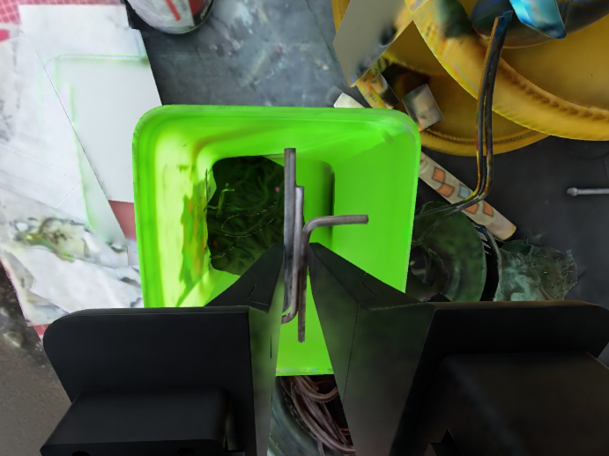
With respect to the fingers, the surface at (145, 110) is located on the left.
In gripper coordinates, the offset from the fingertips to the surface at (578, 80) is five inches to the right, three inches up and one inch forward.
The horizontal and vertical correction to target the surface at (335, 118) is one inch to the right and two inches up.
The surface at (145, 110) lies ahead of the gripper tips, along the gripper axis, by four inches.
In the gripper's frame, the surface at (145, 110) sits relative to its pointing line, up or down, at two inches up.
